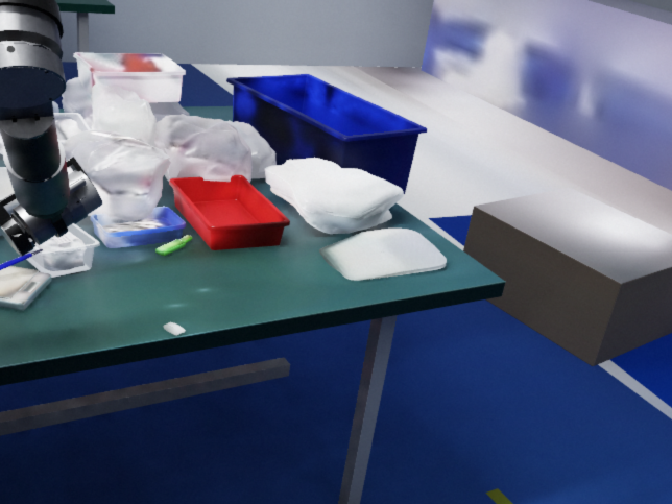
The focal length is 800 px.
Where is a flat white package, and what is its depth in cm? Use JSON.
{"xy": [380, 254], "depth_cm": 165.1}
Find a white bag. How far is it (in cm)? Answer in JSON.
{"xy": [348, 198], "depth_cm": 172.5}
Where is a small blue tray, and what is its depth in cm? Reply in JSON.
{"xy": [162, 219], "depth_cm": 162.4}
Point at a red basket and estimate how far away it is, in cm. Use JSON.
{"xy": [218, 206], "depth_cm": 176.7}
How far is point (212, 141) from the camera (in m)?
1.735
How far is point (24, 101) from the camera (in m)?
0.771
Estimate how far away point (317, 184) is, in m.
1.709
